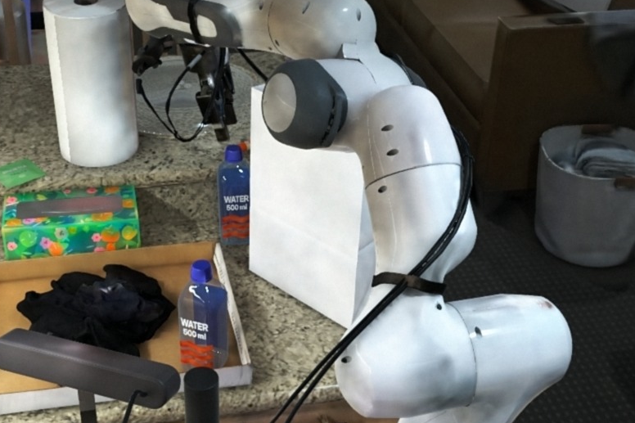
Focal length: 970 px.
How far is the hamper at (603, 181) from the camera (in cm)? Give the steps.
Actual size ≈ 48.7 cm
Endpoints: (597, 266), (608, 124)
Size in pixels = √((608 - 597)² + (266 - 124)²) = 142 px
Depth = focal length · actual size / size in pixels = 970 · 48.7 / 142 = 332.7 cm
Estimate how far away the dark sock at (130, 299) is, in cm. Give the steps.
Actual size ≈ 12.2 cm
Endpoints: (94, 282), (161, 315)
Size in pixels = √((161 - 94)² + (315 - 282)²) = 75 px
Depth = focal length · actual size / size in pixels = 970 · 12.2 / 75 = 157.8 cm
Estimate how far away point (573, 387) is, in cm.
269.3
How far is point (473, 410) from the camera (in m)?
1.03
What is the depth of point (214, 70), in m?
1.57
